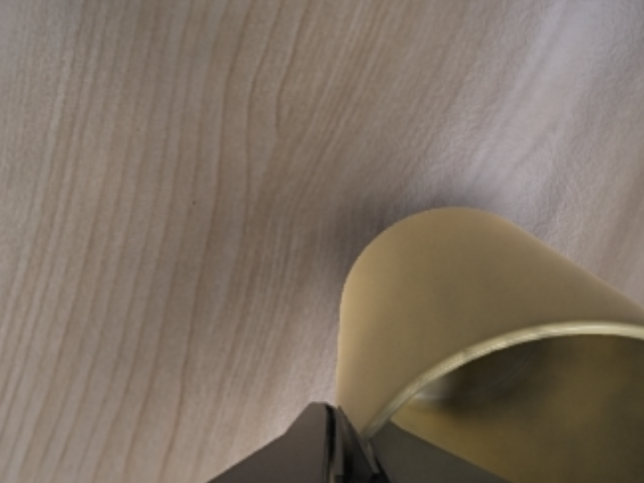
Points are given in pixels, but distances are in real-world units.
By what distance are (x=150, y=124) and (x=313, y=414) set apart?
0.139 m

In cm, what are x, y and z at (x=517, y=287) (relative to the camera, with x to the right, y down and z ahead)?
(3.8, 0.9, 12.7)

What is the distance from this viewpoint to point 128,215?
241mm

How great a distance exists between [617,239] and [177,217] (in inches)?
6.61

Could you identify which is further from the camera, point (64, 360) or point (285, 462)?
point (64, 360)

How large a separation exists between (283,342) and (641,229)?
5.70 inches

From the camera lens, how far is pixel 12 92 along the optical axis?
0.750ft

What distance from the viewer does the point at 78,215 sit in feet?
0.790

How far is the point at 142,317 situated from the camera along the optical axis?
0.252 metres

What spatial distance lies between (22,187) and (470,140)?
0.166m

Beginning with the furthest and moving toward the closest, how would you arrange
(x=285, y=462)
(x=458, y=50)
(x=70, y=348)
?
(x=70, y=348), (x=458, y=50), (x=285, y=462)

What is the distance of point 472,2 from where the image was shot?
0.226 meters

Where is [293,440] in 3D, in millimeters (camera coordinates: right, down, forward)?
(-5, 35, 113)

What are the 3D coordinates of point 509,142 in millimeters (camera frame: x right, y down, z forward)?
(69, -37, 239)

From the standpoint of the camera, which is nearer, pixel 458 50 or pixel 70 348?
pixel 458 50

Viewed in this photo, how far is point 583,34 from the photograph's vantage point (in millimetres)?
230

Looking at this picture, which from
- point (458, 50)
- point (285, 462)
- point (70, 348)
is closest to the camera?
point (285, 462)

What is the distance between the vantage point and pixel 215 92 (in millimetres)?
231

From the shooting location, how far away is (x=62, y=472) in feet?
0.879

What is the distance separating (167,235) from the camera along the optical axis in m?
0.244

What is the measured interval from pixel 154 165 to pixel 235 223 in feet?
0.120

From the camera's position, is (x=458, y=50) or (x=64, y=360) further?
(x=64, y=360)

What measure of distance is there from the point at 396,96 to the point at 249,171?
60 mm
